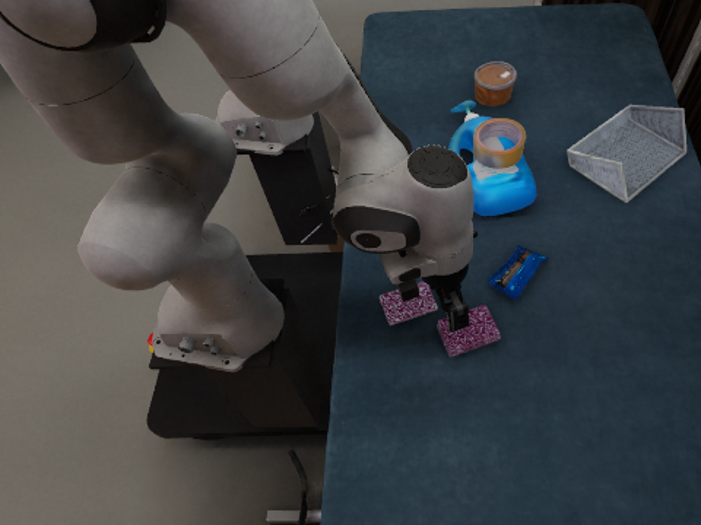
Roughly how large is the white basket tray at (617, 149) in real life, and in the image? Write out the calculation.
True span ≈ 22.6 cm
Opposite edges: (592, 180), (679, 107)
Span in pixels = sqrt((679 - 592)^2 + (180 - 107)^2) = 114 px
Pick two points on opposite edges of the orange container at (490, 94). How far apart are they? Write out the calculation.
True span ≈ 8.1 cm
Opposite edges: (474, 93), (510, 96)
Span in pixels = sqrt((510 - 474)^2 + (96 - 93)^2) = 36 px
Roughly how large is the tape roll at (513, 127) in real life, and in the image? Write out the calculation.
True span ≈ 9.5 cm
Opposite edges: (473, 143), (524, 143)
Span in pixels = 524 - 473 = 51 px
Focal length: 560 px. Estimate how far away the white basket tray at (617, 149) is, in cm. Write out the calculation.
Distance from the camera = focal length * true span / span in pixels = 560 * 22.6 / 114 = 111.0 cm
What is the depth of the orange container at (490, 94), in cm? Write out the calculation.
Distance from the camera = focal length * true span / span in pixels = 560 * 8.1 / 36 = 126.0 cm
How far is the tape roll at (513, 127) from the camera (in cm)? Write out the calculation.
Distance from the camera = focal length * true span / span in pixels = 560 * 9.5 / 51 = 104.3 cm
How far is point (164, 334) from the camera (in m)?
0.918
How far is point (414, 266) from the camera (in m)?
0.755
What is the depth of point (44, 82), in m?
0.503
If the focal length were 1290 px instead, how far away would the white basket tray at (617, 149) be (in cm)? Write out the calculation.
Distance from the camera = focal length * true span / span in pixels = 1290 * 22.6 / 114 = 255.7 cm
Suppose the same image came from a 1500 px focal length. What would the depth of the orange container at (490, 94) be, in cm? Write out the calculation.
Distance from the camera = focal length * true span / span in pixels = 1500 * 8.1 / 36 = 337.5 cm
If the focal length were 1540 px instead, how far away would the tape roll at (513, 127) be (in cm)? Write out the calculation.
Distance from the camera = focal length * true span / span in pixels = 1540 * 9.5 / 51 = 286.9 cm
